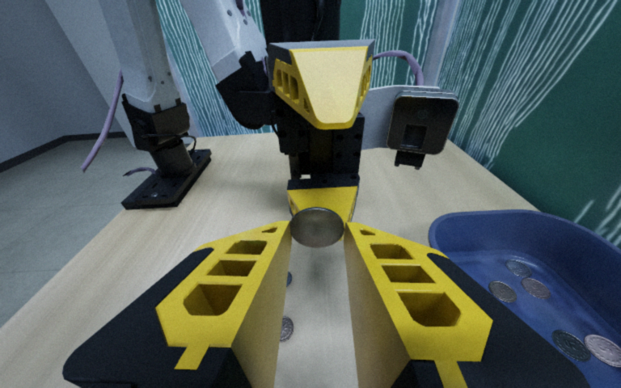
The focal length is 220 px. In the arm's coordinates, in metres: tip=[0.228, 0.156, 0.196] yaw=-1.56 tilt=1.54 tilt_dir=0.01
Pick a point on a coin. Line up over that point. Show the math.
Coin: at (614, 356)
Spot straight below the gripper: (325, 358)
Gap right in the picture ≈ 0.244 m
Gap up in the picture ≈ 0.002 m
Picture right, in the arm's axes = (cos(yaw), sin(yaw)) = (cos(-1.56), sin(-1.56)) = (0.011, -1.000)
Picture up, in the arm's axes = (-sin(yaw), cos(yaw)) = (1.000, 0.011)
Move = gap right × picture right + gap up × picture up = 0.244 × (0.011, -1.000) + 0.002 × (1.000, 0.011) = (0.005, -0.244) m
New position = tip + move = (0.228, 0.156) + (0.005, -0.244) = (0.233, -0.088) m
Length of the move = √(0.005² + (-0.244)²) = 0.244 m
Lined up to begin with (within 0.02 m)? 0.244 ≥ 0.02, so no
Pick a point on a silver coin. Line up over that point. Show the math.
Silver coin: at (516, 265)
Spot straight below the gripper: (325, 358)
Gap right in the picture ≈ 0.228 m
Gap up in the picture ≈ 0.092 m
Picture right, in the arm's axes = (cos(yaw), sin(yaw)) = (cos(-1.56), sin(-1.56)) = (0.011, -1.000)
Picture up, in the arm's axes = (-sin(yaw), cos(yaw)) = (1.000, 0.011)
Move = gap right × picture right + gap up × picture up = 0.228 × (0.011, -1.000) + 0.092 × (1.000, 0.011) = (0.095, -0.227) m
New position = tip + move = (0.228, 0.156) + (0.095, -0.227) = (0.323, -0.071) m
Length of the move = √(0.095² + (-0.227)²) = 0.246 m
Lined up to begin with (within 0.02 m)? 0.246 ≥ 0.02, so no
